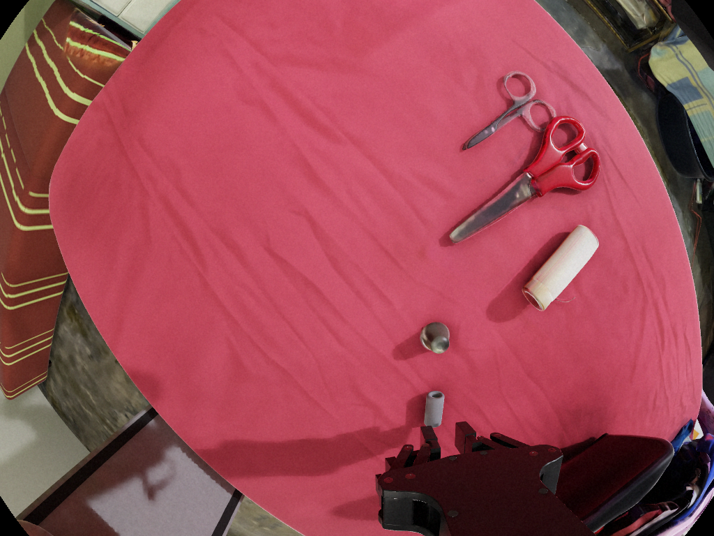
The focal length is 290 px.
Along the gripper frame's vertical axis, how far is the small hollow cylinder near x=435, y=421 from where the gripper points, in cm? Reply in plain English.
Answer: The small hollow cylinder near x=435, y=421 is 0.7 cm up.
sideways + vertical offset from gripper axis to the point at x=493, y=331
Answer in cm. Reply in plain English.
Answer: It's 3.6 cm right and 6.9 cm up in the gripper's frame.
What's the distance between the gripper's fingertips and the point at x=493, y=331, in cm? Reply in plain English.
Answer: Approximately 7.8 cm.
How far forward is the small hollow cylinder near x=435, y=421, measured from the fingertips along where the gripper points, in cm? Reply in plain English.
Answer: 1.3 cm forward.
